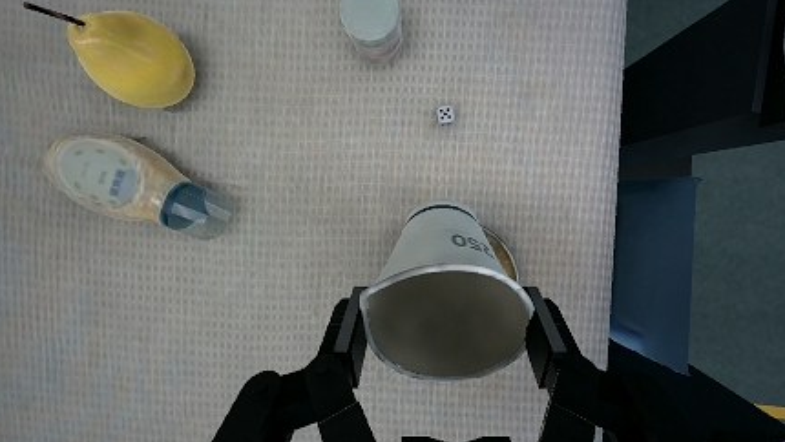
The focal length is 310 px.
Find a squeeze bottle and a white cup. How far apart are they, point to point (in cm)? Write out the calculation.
Squeeze bottle: pixel (132, 190), depth: about 27.8 cm
White cup: pixel (471, 324), depth: about 17.1 cm
Difference across the image: about 30.5 cm
Depth difference = 27.8 - 17.1 = 10.7 cm
Total distance = sqrt(difference across the image^2 + depth difference^2) = sqrt(30.5^2 + 10.7^2) = 32.3 cm
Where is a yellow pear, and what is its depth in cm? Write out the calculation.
Pixel: (165, 66)
Edges: (85, 69), (139, 14)
Apparent span = sqrt((139 - 85)^2 + (69 - 14)^2) = 77 px
Actual span: about 6.2 cm
Depth = focal length * actual span / apparent span = 310 * 6.2 / 77 = 25.0 cm
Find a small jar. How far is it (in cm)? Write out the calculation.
Pixel: (391, 50)
Edges: (360, 53), (403, 41)
Apparent span = sqrt((403 - 360)^2 + (53 - 41)^2) = 45 px
Actual span: about 4.5 cm
Depth = focal length * actual span / apparent span = 310 * 4.5 / 45 = 31.0 cm
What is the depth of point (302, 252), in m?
0.32
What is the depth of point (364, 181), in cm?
31.9
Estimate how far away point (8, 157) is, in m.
0.32
